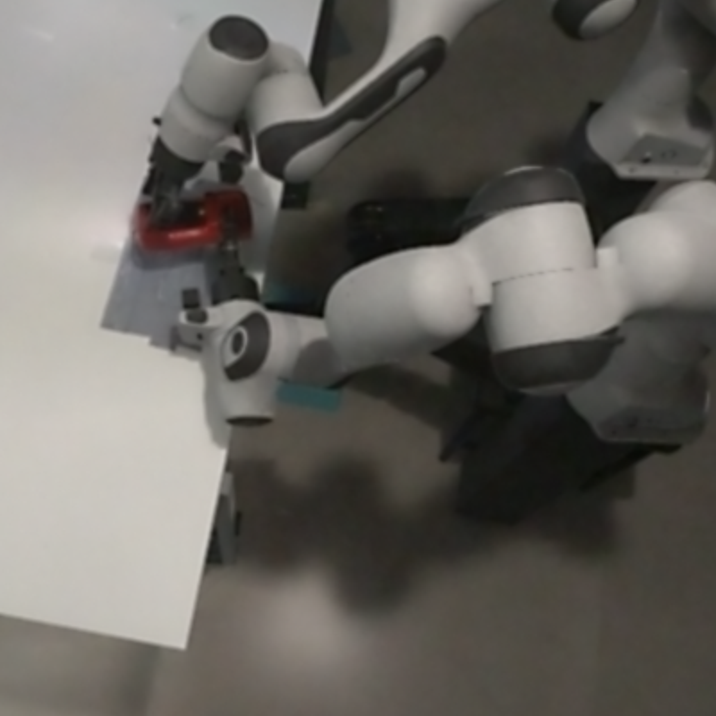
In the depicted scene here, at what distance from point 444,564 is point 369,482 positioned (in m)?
0.26

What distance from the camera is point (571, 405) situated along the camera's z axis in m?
1.25

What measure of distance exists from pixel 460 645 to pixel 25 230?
125.6cm

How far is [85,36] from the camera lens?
1447mm

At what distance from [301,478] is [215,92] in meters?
1.10

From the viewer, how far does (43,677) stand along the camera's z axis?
1577mm

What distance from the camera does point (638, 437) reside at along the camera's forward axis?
4.056 ft

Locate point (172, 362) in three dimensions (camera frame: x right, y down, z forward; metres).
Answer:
(-0.296, 0.008, 1.198)

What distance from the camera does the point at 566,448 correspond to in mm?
1360

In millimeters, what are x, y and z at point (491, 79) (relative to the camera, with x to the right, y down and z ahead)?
(385, -827, 2424)

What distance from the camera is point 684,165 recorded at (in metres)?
1.46

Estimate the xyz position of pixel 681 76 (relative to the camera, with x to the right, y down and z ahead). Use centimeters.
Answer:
(49.0, -43.2, 128.8)

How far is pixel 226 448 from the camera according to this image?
1.15 meters

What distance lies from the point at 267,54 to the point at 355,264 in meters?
0.69

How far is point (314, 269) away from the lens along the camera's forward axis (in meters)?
2.08

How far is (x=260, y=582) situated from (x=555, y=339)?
1.20 meters

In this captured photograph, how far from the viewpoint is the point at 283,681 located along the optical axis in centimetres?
164.5
